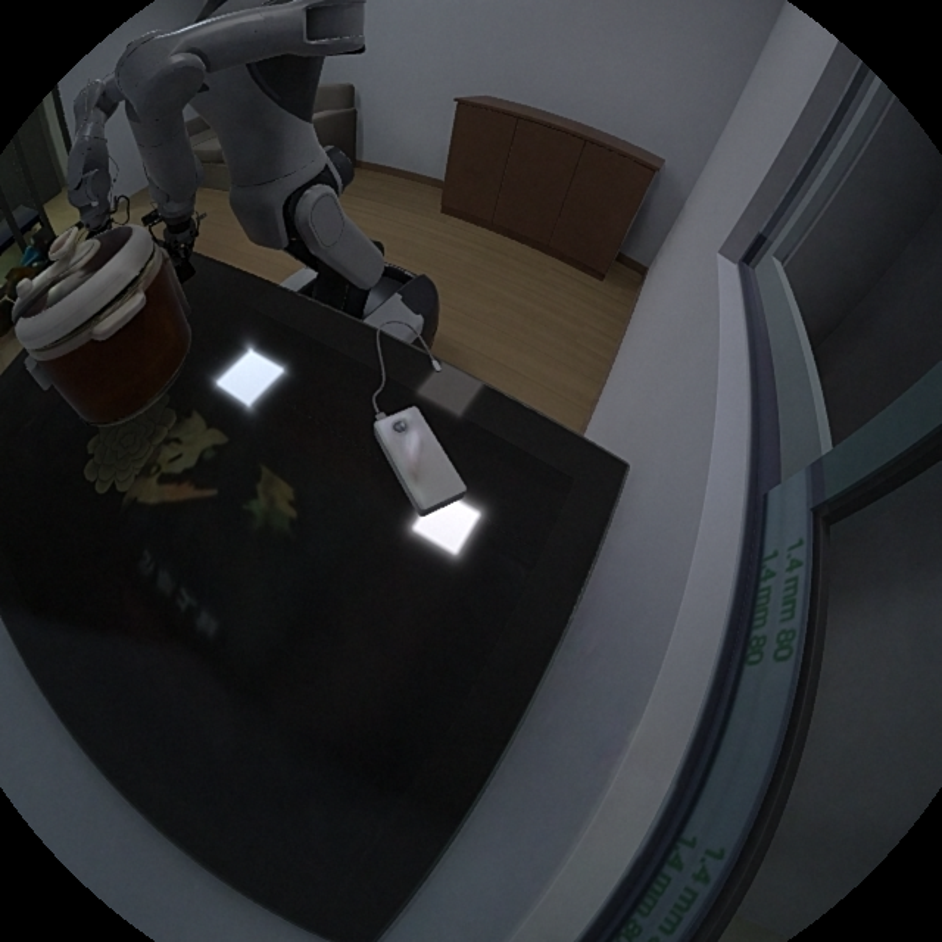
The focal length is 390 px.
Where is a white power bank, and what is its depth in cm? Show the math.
Position in the image: (417, 440)
Edges: (396, 473), (441, 448)
Apparent size = √((441 − 396)² + (473 − 448)²) = 51 px
Actual size ≈ 7.1 cm
Depth = focal length × actual size ÷ apparent size = 390 × 7.1 ÷ 51 = 54.3 cm
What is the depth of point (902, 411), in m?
0.156
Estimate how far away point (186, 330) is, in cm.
52.7
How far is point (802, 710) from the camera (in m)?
0.151
